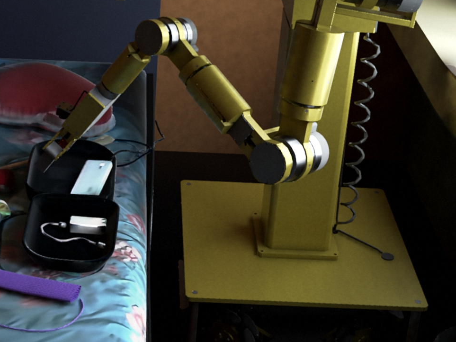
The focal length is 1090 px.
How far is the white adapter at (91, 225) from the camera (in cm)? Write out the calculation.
Physical size ~ 7.4 cm
Edge pixels: (69, 224), (105, 226)
Size in the image = sqrt((105 - 69)**2 + (226 - 224)**2) = 36 px
Depth = focal length * physical size / size in the image = 1090 * 7.4 / 36 = 224.1 cm
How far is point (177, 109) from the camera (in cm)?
340.2
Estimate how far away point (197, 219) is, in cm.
251.1
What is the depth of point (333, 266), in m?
2.36
